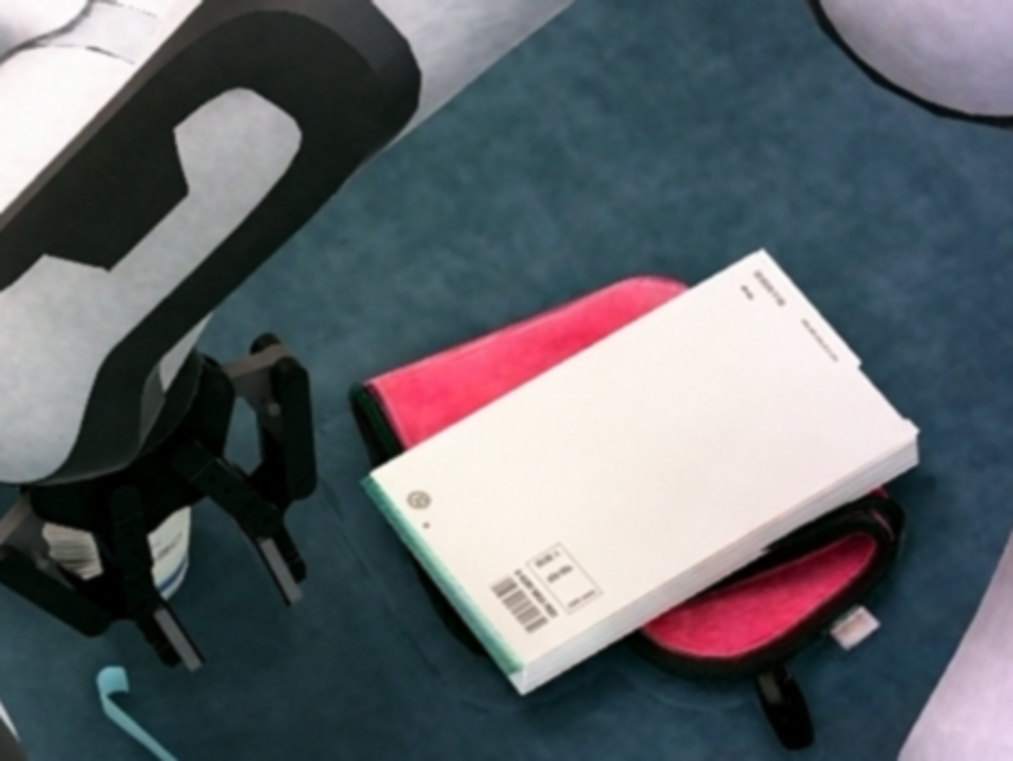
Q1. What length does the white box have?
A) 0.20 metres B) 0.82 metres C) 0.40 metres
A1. A

